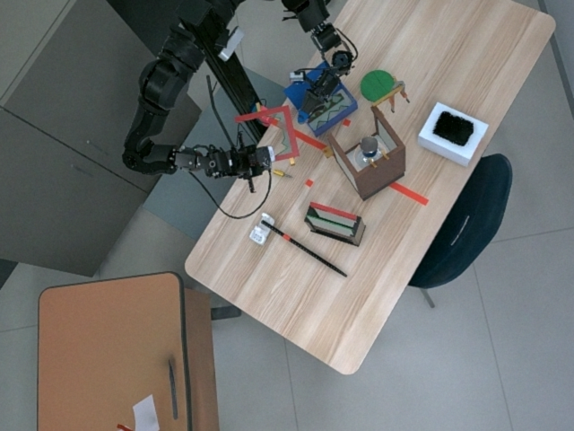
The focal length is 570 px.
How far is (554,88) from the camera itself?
2.342 metres

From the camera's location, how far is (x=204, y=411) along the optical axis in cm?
177.1

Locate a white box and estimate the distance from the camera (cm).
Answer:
(431, 143), 159.5 cm

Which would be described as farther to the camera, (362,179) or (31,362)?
(31,362)

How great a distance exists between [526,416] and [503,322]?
343mm

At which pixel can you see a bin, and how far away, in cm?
(332, 120), 169.6 cm

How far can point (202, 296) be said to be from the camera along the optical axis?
1.902 m

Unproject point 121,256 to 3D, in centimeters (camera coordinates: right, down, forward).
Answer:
(-74.7, 18.4, 257.1)

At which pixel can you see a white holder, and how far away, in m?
[262,232], 1.670 m

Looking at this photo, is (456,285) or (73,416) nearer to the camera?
(73,416)

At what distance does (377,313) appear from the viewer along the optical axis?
158.9 centimetres

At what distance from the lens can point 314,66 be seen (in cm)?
179.0

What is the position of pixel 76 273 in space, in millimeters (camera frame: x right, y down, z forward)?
(-886, 244, 2401)

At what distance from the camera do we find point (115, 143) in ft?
7.111

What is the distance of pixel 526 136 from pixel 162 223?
1596 millimetres

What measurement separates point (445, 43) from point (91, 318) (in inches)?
53.50

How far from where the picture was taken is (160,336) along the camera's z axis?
1.678 meters

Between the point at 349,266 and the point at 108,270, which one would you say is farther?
the point at 108,270

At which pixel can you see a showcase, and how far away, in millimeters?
(379, 180), 1565 millimeters

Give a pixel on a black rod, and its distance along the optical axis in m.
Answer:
(301, 246), 1.649 m

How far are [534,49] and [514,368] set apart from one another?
117.1cm

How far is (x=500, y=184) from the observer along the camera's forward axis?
1.549 metres
